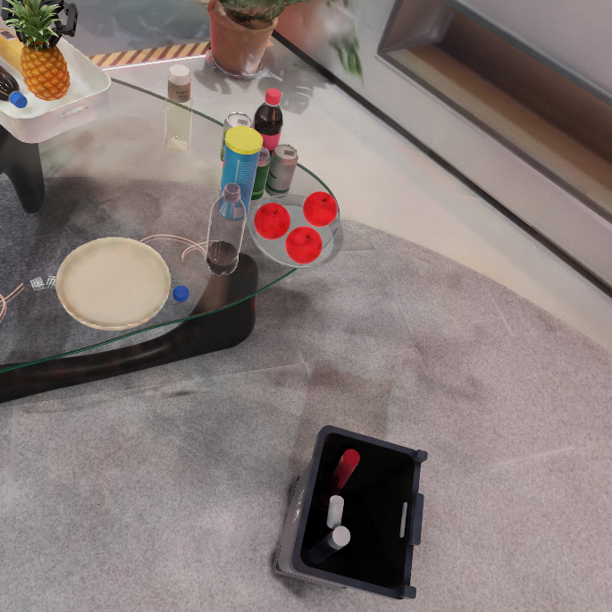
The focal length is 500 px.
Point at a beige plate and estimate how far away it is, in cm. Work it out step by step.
Position in the image: (128, 299)
Edge pixels: (55, 283), (170, 283)
Apparent size = 170 - 55 = 115 px
Physical size: about 19.8 cm
Distance = focal length * physical size / apparent size = 500 * 19.8 / 115 = 86.1 cm
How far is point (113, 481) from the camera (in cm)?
108.8
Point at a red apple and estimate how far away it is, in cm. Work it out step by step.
Position in the image: (297, 248)
Edge pixels: (303, 226), (303, 264)
Apparent size = 264 - 226 = 38 px
Physical size: about 7.8 cm
Distance = focal length * physical size / apparent size = 500 * 7.8 / 38 = 102.6 cm
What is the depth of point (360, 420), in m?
1.297
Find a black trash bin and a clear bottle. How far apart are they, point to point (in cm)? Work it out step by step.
Black trash bin: pixel (350, 527), depth: about 111.0 cm
Clear bottle: pixel (227, 212), depth: about 85.2 cm
Offset across the image: about 70.7 cm
Depth offset = 111.0 - 85.2 = 25.8 cm
Total distance = sqrt(offset across the image^2 + depth offset^2) = sqrt(70.7^2 + 25.8^2) = 75.3 cm
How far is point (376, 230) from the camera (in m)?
1.714
